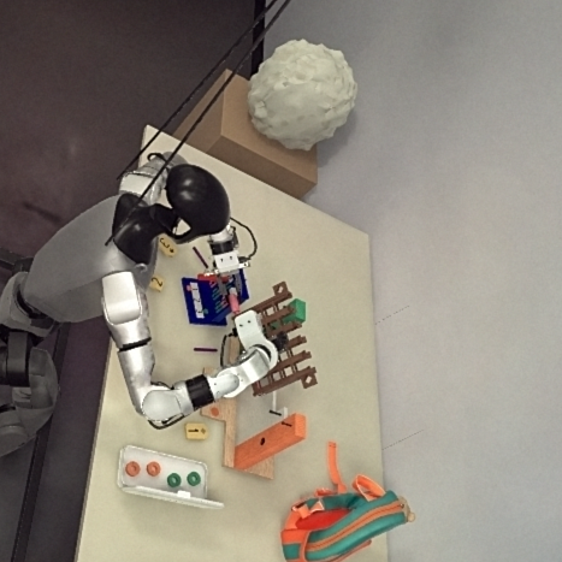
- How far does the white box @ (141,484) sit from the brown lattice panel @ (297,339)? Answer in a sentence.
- It's about 0.44 m.
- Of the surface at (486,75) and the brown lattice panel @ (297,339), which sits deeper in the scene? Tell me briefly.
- Probably the surface at (486,75).
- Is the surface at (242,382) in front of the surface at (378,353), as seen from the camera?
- Yes
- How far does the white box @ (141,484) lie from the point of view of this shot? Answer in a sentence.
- Its depth is about 1.56 m.
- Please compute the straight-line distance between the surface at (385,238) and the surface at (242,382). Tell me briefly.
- roughly 1.08 m
